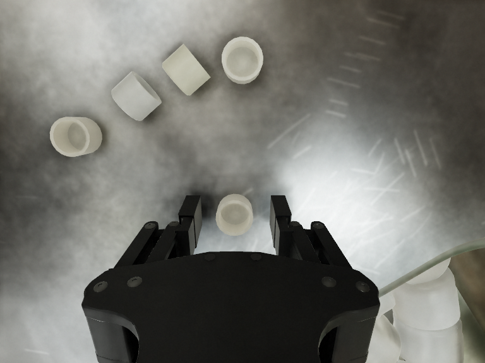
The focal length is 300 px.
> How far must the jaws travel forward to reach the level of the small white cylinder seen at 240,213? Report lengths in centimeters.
0.6 cm.
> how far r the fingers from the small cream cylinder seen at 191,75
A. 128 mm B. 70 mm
B.
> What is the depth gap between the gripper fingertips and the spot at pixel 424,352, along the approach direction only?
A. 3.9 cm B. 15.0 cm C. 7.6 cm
A.
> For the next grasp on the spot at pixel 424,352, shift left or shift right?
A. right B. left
A.
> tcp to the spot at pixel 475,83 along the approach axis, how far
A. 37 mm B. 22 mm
B.
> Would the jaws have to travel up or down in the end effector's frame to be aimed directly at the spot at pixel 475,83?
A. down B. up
B.
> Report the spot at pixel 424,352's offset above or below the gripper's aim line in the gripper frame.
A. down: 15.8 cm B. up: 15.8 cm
A.
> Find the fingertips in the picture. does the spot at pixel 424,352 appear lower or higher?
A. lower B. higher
A.
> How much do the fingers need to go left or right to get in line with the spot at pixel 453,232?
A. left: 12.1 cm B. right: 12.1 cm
B.
